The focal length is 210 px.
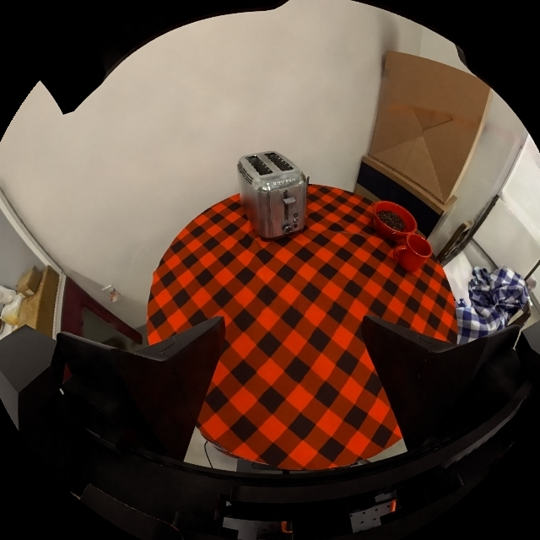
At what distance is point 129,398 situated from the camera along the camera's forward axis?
0.036 m

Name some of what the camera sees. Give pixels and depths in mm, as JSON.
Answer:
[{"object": "red mug", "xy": [417, 247], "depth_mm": 520}, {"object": "silver toaster", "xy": [265, 206], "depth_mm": 491}, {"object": "small carton", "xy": [36, 280], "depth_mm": 412}, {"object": "red bowl", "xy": [409, 225], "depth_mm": 574}, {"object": "chair", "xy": [495, 237], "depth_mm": 622}]

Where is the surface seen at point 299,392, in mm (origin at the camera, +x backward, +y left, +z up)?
(-354, -59, -242)

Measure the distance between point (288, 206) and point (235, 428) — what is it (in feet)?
1.713

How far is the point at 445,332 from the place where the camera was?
0.395 m

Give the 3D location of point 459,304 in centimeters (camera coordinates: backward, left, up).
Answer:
(-61.8, -82.4, -14.9)

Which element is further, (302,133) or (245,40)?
(302,133)

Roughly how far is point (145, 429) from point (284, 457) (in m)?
0.391

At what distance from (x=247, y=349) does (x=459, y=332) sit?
0.903 m

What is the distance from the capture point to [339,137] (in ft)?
2.710

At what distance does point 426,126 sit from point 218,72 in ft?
2.939

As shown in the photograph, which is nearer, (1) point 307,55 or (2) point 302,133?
(1) point 307,55

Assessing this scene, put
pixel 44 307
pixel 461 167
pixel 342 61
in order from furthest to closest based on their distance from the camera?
pixel 461 167 > pixel 342 61 > pixel 44 307

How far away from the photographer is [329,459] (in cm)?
26.4

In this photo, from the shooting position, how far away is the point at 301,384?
36.4 cm

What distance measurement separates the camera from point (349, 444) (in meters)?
0.279

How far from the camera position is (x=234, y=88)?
0.484m

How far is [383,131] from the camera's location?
0.803 meters
